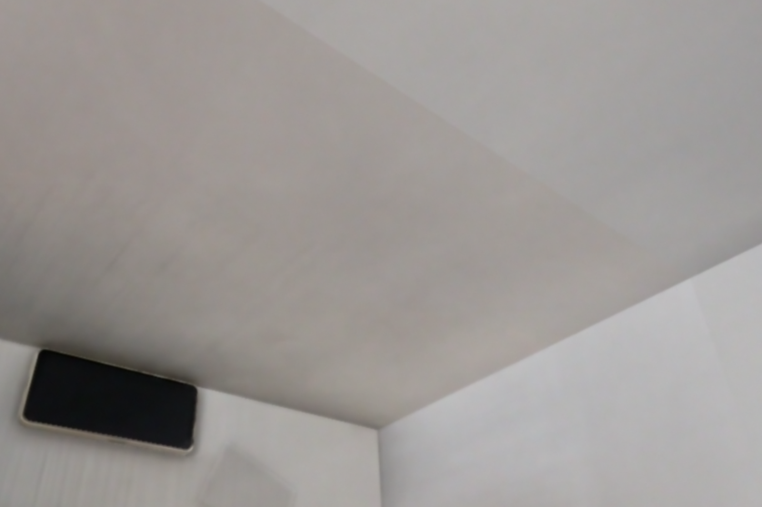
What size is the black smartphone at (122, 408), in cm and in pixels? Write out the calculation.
Actual size ≈ 16.6 cm
Endpoints: (25, 385), (195, 426)
Size in the image = sqrt((195 - 25)^2 + (426 - 385)^2) = 175 px
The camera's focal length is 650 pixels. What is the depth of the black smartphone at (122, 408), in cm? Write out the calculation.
Depth = focal length * actual size / size in the image = 650 * 16.6 / 175 = 61.7 cm
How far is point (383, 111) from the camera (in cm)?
41.3
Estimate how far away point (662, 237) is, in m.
0.548
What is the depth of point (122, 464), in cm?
63.8
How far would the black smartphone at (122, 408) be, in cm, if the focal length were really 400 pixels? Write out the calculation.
Depth = focal length * actual size / size in the image = 400 * 16.6 / 175 = 37.9 cm
